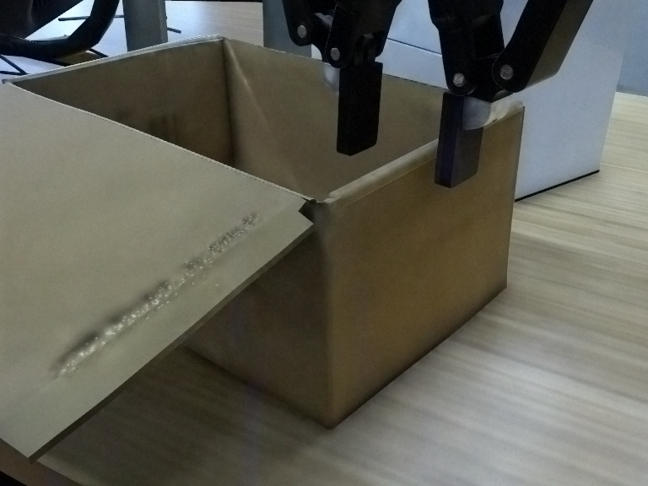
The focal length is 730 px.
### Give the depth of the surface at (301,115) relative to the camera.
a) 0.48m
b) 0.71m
a)

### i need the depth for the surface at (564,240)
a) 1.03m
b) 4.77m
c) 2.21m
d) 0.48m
d)

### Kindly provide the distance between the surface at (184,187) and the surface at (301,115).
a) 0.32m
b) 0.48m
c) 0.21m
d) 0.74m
c)

